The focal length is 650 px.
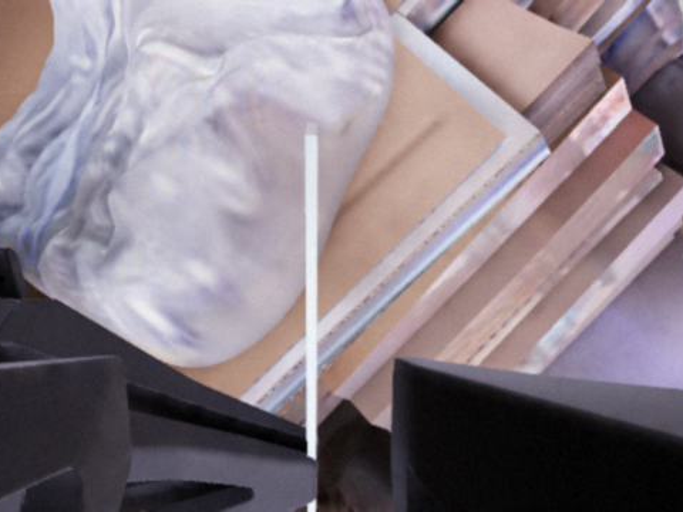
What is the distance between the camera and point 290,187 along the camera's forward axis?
357mm

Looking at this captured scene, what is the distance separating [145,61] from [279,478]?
26.2cm

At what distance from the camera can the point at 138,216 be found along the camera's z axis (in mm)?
325

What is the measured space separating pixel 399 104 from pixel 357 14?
0.064 m

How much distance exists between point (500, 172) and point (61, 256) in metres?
0.244

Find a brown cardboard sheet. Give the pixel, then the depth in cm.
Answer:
(481,177), 34.8 cm

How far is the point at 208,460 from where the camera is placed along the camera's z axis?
0.475 ft

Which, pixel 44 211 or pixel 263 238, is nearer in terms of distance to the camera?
pixel 263 238

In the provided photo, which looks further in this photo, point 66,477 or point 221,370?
point 221,370

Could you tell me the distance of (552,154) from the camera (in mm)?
449

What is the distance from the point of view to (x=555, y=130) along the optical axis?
0.413 m

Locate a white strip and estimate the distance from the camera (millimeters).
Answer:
(310, 208), 117 millimeters

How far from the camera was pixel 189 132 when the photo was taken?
13.24 inches

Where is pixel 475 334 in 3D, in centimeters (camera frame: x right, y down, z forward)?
(10.2, 6.0, 49.4)

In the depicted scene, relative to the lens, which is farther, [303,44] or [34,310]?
[303,44]

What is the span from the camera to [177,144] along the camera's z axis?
1.095 feet

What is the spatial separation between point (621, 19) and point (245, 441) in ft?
1.849

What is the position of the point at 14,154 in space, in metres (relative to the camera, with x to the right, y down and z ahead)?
(-0.221, -0.069, 0.437)

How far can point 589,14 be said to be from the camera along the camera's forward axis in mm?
558
